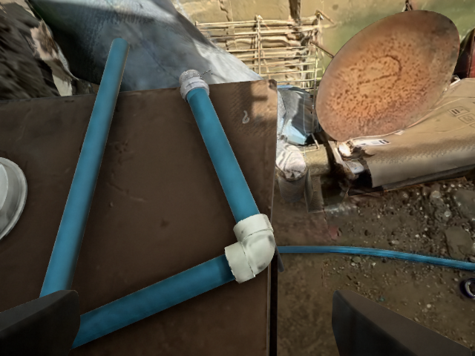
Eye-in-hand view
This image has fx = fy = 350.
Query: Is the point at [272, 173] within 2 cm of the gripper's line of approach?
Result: no
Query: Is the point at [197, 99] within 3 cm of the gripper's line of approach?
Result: no
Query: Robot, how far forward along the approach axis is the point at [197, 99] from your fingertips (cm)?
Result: 27.1 cm
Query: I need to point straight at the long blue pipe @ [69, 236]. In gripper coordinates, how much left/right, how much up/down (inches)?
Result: left by 5.1 in; down by 1.9 in
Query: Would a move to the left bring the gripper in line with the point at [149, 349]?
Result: yes
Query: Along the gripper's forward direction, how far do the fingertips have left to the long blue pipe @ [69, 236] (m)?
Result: 0.196 m
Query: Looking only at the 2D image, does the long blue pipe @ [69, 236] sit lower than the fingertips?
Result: no
